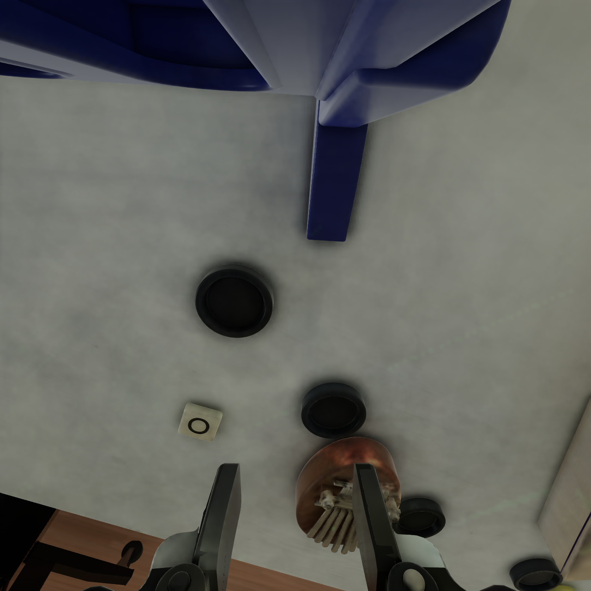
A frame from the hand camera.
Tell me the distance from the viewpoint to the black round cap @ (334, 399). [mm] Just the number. 161
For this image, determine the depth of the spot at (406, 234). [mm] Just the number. 129
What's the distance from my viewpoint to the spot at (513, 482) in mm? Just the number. 193
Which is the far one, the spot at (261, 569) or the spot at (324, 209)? spot at (261, 569)
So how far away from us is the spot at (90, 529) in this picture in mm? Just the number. 1300
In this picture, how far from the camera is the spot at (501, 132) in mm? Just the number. 113
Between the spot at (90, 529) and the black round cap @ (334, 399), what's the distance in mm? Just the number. 1641
